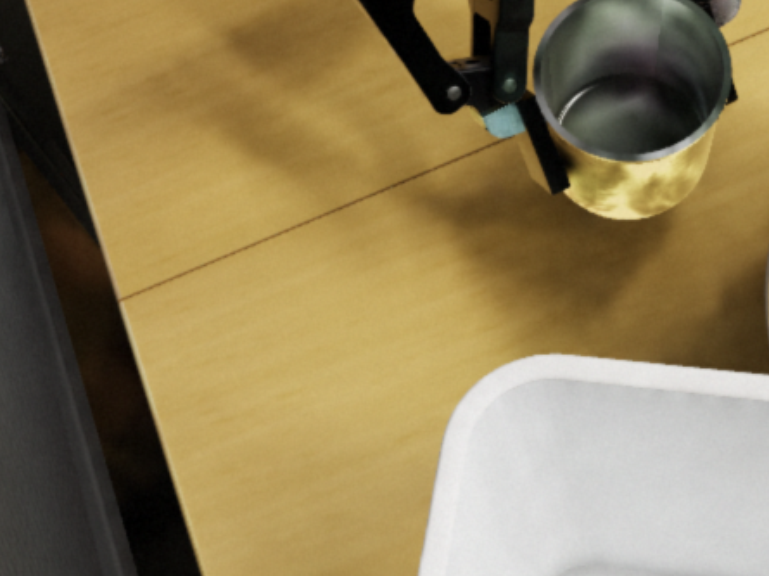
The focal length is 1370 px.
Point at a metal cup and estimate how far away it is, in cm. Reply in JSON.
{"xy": [652, 57], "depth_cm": 48.6}
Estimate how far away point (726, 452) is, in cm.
34.9
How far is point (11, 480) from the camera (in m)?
0.507
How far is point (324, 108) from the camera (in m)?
0.565
